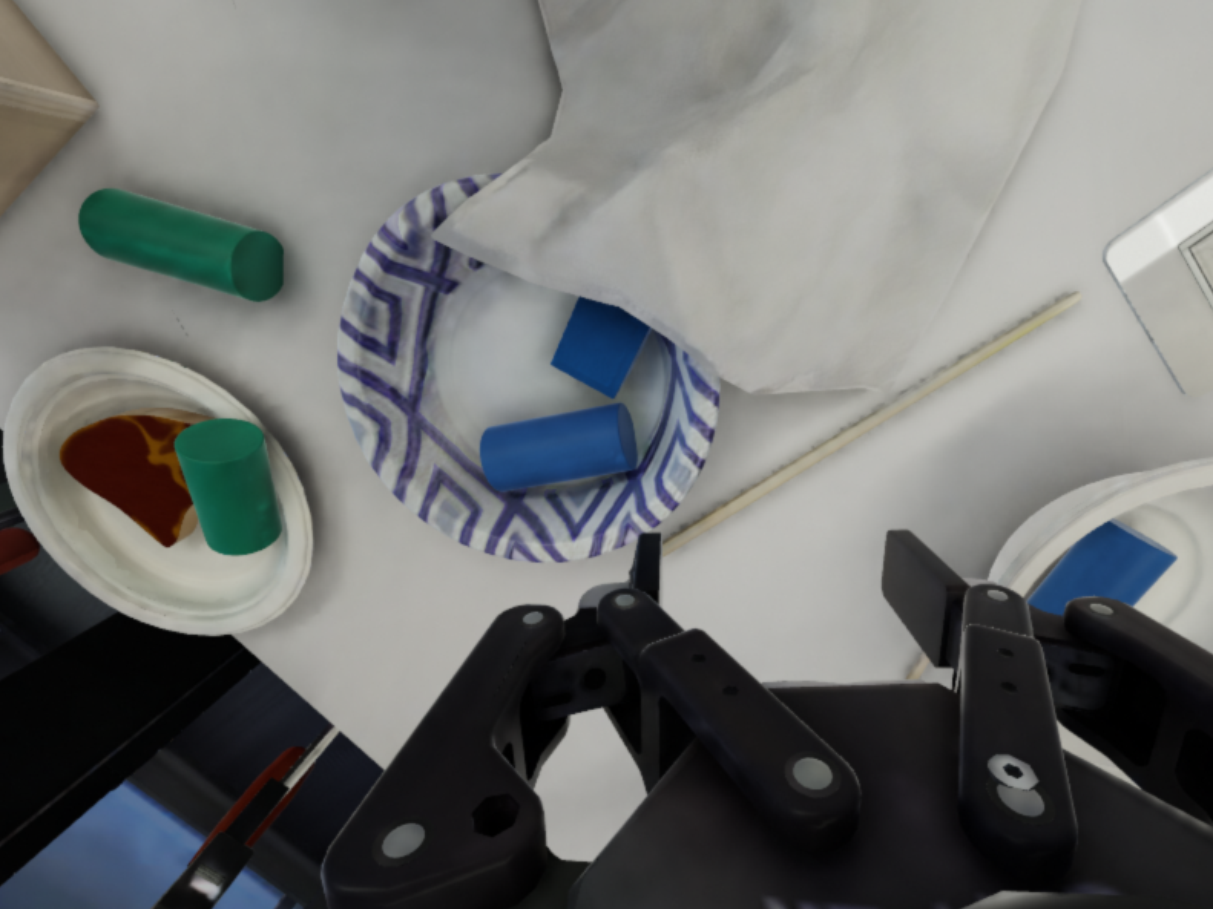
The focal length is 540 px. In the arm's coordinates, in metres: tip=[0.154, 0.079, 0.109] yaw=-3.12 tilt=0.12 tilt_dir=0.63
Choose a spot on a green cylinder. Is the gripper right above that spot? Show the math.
Green cylinder: at (220, 259)
Going straight down, the gripper lands at: (756, 458)
Error right in the image ≈ -0.210 m
Error up in the image ≈ 0.088 m
Image right, in the arm's axes = (cos(yaw), sin(yaw)) = (cos(-3.12), sin(-3.12)) = (-1.000, -0.022)
Image up, in the arm's axes = (-sin(yaw), cos(yaw)) = (0.022, -1.000)
Move = error right · image right + error up · image up = -0.210 · (-1.000, -0.022) + 0.088 · (0.022, -1.000) = (0.212, -0.083) m
Goal = tip + move = (0.154, 0.079) + (0.212, -0.083) = (0.366, -0.004) m
Length of the move = √(0.212² + (-0.083)²) = 0.228 m
Lined up (within 0.02 m)? 0.228 ≥ 0.02, so no
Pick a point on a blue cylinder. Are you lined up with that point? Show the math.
Blue cylinder: at (509, 451)
Going straight down, the gripper lands at: (756, 458)
Error right in the image ≈ -0.103 m
Error up in the image ≈ 0.012 m
Image right, in the arm's axes = (cos(yaw), sin(yaw)) = (cos(-3.12), sin(-3.12)) = (-1.000, -0.022)
Image up, in the arm's axes = (-sin(yaw), cos(yaw)) = (0.022, -1.000)
Move = error right · image right + error up · image up = -0.103 · (-1.000, -0.022) + 0.012 · (0.022, -1.000) = (0.103, -0.010) m
Goal = tip + move = (0.154, 0.079) + (0.103, -0.010) = (0.257, 0.069) m
Length of the move = √(0.103² + (-0.010)²) = 0.103 m
Lined up (within 0.02 m)? 0.103 ≥ 0.02, so no
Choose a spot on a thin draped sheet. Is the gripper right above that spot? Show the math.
Thin draped sheet: at (790, 39)
Going straight down, the gripper lands at: (756, 458)
Error right in the image ≈ 0.005 m
Error up in the image ≈ 0.154 m
Image right, in the arm's axes = (cos(yaw), sin(yaw)) = (cos(-3.12), sin(-3.12)) = (-1.000, -0.022)
Image up, in the arm's axes = (-sin(yaw), cos(yaw)) = (0.022, -1.000)
Move = error right · image right + error up · image up = 0.005 · (-1.000, -0.022) + 0.154 · (0.022, -1.000) = (-0.002, -0.154) m
Goal = tip + move = (0.154, 0.079) + (-0.002, -0.154) = (0.152, -0.075) m
Length of the move = √((-0.002)² + (-0.154)²) = 0.154 m
Lined up (within 0.02 m)? 0.154 ≥ 0.02, so no
